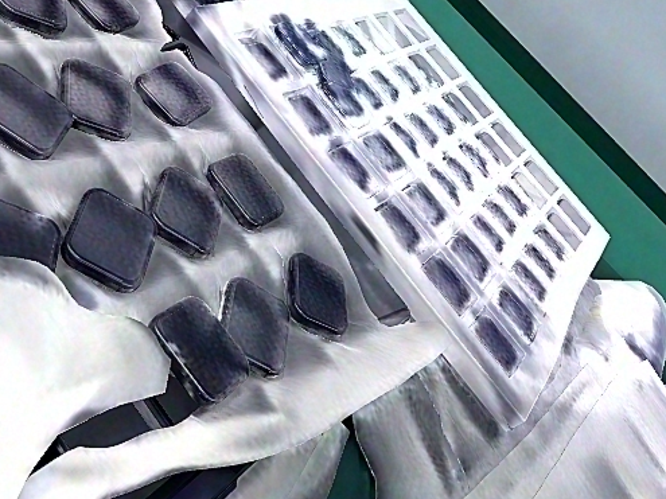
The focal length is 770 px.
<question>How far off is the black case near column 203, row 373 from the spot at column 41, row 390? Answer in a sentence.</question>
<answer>They're about 8.8cm apart.</answer>
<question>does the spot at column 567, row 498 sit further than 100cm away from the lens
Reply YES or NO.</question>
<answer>NO</answer>
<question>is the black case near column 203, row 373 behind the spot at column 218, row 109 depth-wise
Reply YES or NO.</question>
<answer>NO</answer>
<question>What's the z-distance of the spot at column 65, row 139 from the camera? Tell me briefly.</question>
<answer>Estimated at 36.4cm.</answer>
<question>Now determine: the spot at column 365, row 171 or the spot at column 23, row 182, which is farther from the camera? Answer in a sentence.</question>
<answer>I'd go with the spot at column 365, row 171.</answer>
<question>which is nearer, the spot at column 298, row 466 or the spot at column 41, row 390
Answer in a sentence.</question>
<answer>That's the spot at column 41, row 390.</answer>
